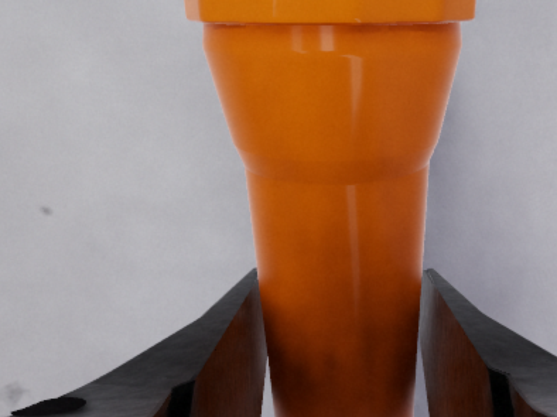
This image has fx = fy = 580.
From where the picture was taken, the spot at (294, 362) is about 118 millimeters away.
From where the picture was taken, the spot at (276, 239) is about 110 millimeters away.
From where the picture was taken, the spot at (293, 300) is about 113 millimeters away.
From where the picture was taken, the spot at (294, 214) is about 105 millimeters away.
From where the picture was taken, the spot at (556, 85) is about 191 millimeters away.
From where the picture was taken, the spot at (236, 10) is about 91 millimeters away.
